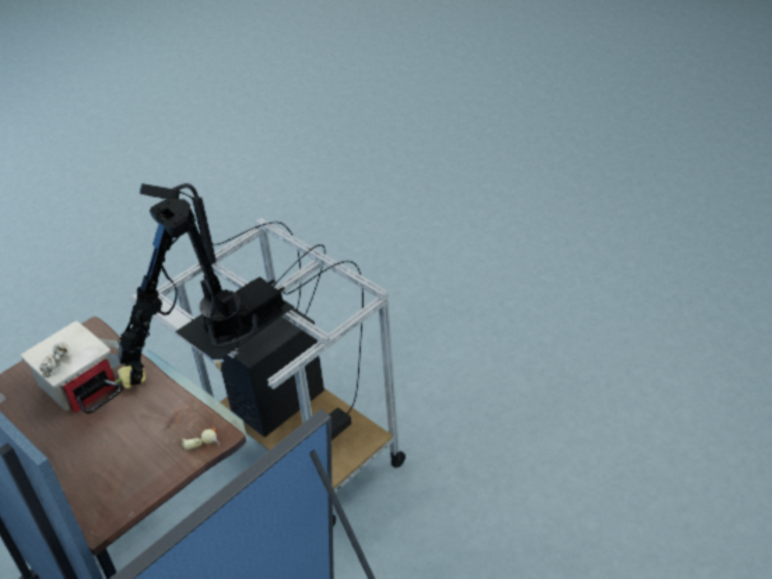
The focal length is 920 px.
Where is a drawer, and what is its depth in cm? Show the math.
Position in the image: (86, 389)
Edge pixels: (67, 404), (113, 375)
Span in pixels = √((113 - 67)² + (404 - 375)²) = 54 px
Real span ≈ 11.9 cm
Depth = focal length × real span / span in pixels = 920 × 11.9 / 54 = 202.7 cm
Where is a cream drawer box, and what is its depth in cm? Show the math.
Position in the image: (81, 358)
Edge pixels: (40, 386), (92, 334)
Span in pixels = √((92 - 40)² + (386 - 334)²) = 74 px
Real span ≈ 17.2 cm
Depth = focal length × real span / span in pixels = 920 × 17.2 / 74 = 213.8 cm
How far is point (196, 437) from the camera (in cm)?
204.9
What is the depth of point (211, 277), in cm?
214.8
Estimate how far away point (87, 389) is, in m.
2.112
